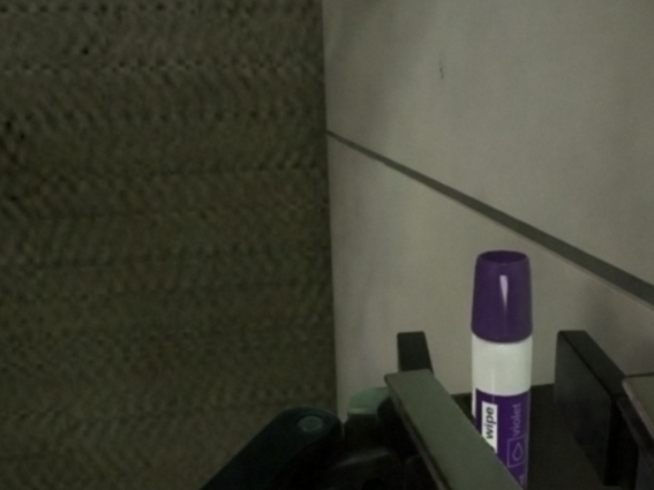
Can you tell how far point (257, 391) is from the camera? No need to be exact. ~116 centimeters.
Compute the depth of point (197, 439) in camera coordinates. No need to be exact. ~117 centimeters.
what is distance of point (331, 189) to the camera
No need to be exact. ~106 centimeters.
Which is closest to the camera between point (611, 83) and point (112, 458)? Point (611, 83).
